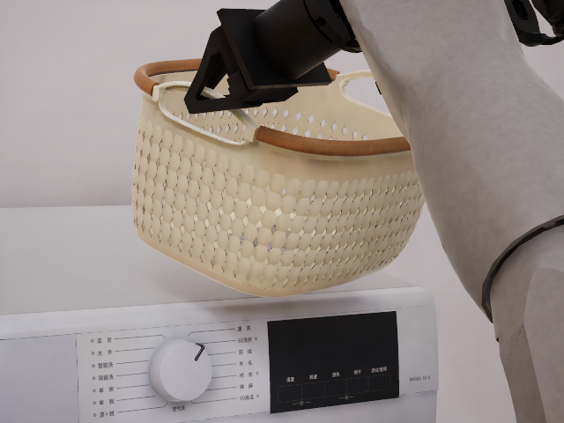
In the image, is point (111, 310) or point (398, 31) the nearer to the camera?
point (398, 31)

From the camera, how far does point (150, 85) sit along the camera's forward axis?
3.519ft

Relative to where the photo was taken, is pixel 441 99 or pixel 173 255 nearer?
pixel 441 99

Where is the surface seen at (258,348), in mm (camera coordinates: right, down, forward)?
(-22, 127, 1176)

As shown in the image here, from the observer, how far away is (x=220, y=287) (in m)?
1.232

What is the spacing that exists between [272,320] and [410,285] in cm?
19.4

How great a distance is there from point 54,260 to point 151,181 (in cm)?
22.3

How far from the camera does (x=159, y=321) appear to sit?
44.25 inches

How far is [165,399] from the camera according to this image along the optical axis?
112.3cm

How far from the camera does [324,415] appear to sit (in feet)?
4.000

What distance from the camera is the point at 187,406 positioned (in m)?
1.135

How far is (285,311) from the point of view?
1195 millimetres

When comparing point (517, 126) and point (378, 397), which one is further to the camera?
point (378, 397)

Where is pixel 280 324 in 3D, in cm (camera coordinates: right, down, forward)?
(-0.1, 10.6, 119.0)

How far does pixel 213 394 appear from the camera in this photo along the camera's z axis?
114.9cm

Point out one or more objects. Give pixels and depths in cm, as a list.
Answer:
- cream laundry basket (251, 244): 105.0 cm

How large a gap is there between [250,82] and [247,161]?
10.8 centimetres

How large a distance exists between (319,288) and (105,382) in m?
0.203
